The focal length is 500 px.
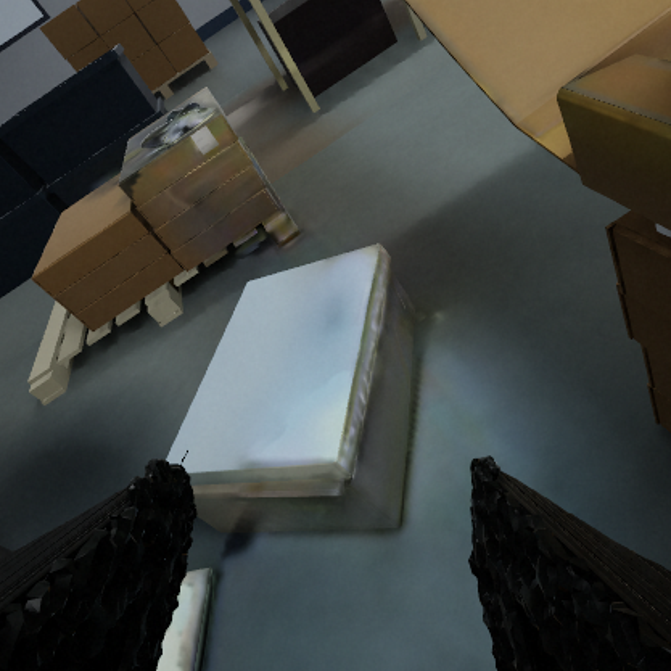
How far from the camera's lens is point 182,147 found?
1.162 metres

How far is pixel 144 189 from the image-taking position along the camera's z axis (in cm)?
119.2

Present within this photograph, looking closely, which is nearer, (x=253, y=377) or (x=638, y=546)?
(x=638, y=546)

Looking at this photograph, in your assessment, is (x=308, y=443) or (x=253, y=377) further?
(x=253, y=377)

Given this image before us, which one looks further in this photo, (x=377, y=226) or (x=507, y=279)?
(x=377, y=226)

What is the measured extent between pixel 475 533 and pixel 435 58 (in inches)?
76.26

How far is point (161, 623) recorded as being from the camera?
84mm

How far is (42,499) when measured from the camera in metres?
1.105

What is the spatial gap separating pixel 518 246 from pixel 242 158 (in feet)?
2.344

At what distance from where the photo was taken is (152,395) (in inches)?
45.69

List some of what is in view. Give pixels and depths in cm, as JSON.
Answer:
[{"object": "white slab", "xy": [308, 361], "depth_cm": 71.3}]

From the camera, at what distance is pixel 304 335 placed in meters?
0.755

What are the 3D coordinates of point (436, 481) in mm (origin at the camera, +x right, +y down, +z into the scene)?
(133, 183, 682)

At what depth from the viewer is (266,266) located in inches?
50.97

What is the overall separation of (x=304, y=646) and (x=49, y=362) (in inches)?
43.39

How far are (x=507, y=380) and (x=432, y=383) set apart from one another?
11.5 centimetres

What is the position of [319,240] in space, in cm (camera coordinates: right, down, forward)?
(-4.0, -25.3, 124.7)

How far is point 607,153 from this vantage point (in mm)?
278
